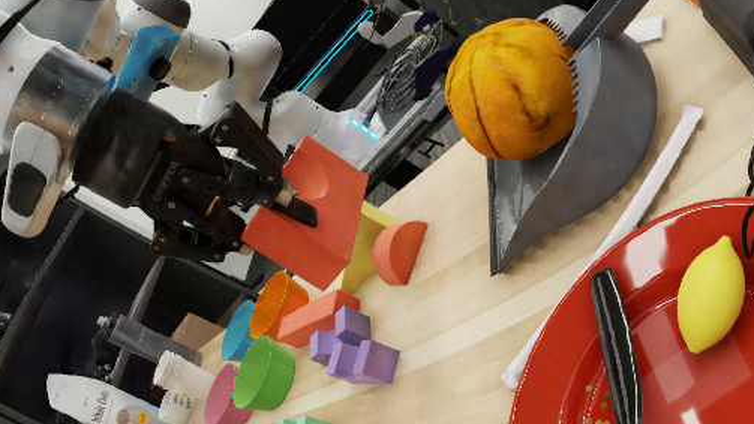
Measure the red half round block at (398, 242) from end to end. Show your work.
True size ≈ 7.5 cm
Edges: (385, 281), (406, 221)
Size in pixels = √((406 - 385)² + (281 - 221)²) = 64 px
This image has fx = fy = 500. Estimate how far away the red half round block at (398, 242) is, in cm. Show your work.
Distance = focal length × true size / size in pixels = 500 × 7.5 / 64 = 58.6 cm
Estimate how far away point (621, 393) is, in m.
0.234
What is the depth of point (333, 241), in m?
0.362
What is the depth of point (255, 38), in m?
0.988
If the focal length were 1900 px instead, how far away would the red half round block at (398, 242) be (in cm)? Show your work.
Distance = focal length × true size / size in pixels = 1900 × 7.5 / 64 = 222.7 cm
